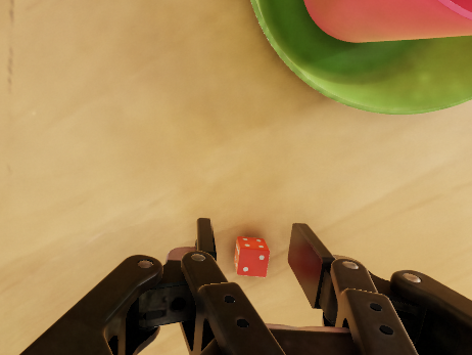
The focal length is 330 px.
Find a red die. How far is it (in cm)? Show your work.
Location: (248, 250)
Opposite edges: (250, 276), (253, 237)
Apparent span = sqrt((253 - 250)^2 + (276 - 237)^2) = 39 px
Actual span ≈ 2.0 cm
Distance = focal length * actual span / apparent span = 330 * 2.0 / 39 = 16.9 cm
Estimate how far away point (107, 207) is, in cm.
18.1
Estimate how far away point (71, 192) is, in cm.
17.9
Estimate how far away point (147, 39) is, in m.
0.16
